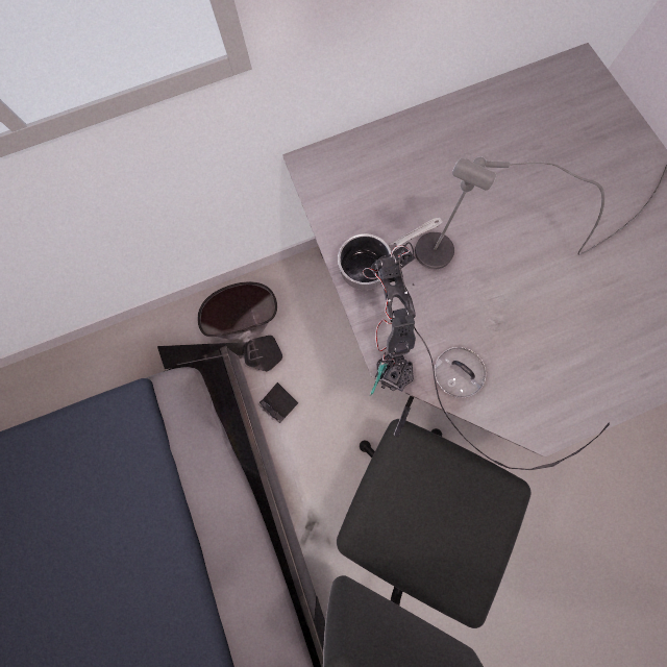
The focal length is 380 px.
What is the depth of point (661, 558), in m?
1.612
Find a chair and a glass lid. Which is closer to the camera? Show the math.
Chair: at (412, 485), depth ≈ 122.6 cm
Glass lid: at (466, 378), depth ≈ 106.2 cm
Depths: 106.2 < 122.6
Answer: glass lid
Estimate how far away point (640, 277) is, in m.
1.139
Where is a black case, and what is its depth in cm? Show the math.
Pixel: (282, 400)
Endpoints: (267, 393), (289, 413)
Apparent size = √((289 - 267)² + (413 - 393)²) = 30 px
Real size ≈ 14.1 cm
Depth = focal length × real size / apparent size = 380 × 14.1 / 30 = 178.6 cm
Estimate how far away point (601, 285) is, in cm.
113.7
